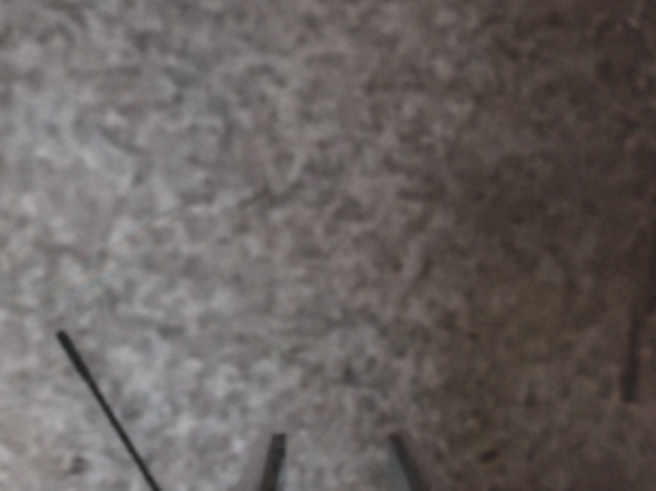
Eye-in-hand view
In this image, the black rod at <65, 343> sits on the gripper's left.
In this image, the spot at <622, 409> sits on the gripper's right.
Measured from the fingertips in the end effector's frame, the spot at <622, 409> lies 12.9 centimeters to the right, 1.1 centimeters down and 9.7 centimeters forward.
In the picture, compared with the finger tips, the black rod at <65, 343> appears higher.
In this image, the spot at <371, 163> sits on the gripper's right.
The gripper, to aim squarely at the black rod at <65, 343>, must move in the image up.
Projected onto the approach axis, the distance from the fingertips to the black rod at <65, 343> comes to 5.2 centimeters.
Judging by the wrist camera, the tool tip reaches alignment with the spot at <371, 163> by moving up.
